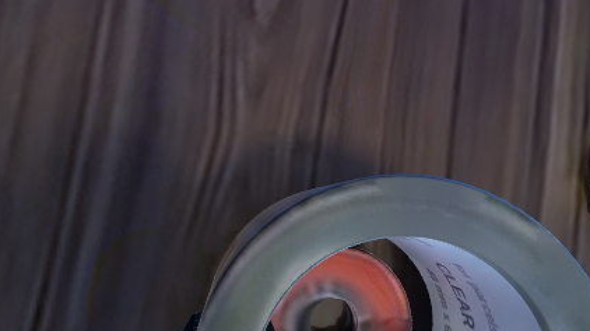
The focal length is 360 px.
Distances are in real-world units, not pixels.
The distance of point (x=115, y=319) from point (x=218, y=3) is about 16.1 cm.
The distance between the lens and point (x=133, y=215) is 15.9 cm.
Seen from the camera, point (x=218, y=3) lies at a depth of 18.0 cm.
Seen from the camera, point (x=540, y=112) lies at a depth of 20.5 cm.
